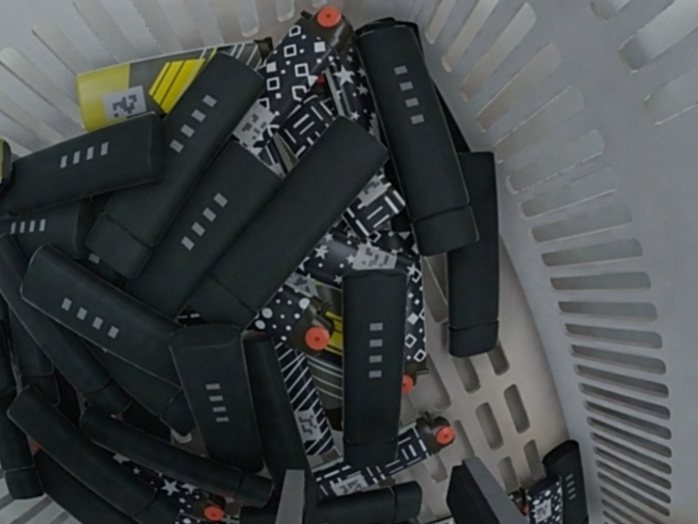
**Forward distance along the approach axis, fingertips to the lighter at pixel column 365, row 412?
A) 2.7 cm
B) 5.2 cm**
B) 5.2 cm

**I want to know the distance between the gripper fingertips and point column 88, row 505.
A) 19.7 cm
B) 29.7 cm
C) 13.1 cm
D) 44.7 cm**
C) 13.1 cm

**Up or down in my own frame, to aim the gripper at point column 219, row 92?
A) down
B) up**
B) up

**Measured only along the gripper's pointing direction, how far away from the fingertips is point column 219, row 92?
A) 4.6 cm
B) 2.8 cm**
A) 4.6 cm

